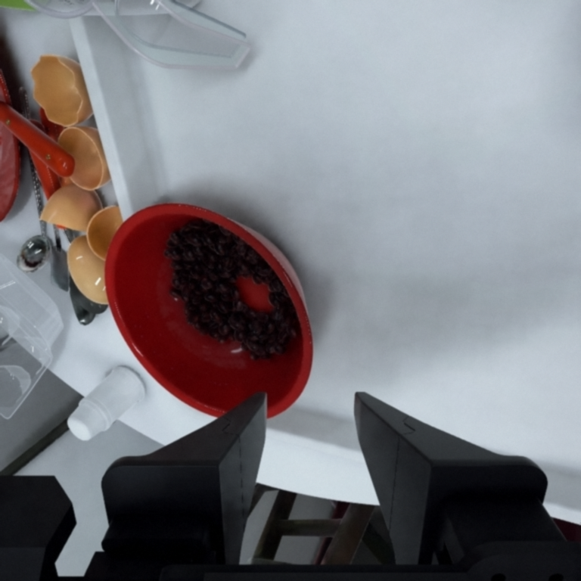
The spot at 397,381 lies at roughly 31.2 cm from the camera.
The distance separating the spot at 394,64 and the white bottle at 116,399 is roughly 37.8 cm.
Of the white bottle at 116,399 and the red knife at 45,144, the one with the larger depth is the white bottle.
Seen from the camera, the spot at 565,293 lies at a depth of 23.8 cm.
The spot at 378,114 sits 23.8 cm from the camera.
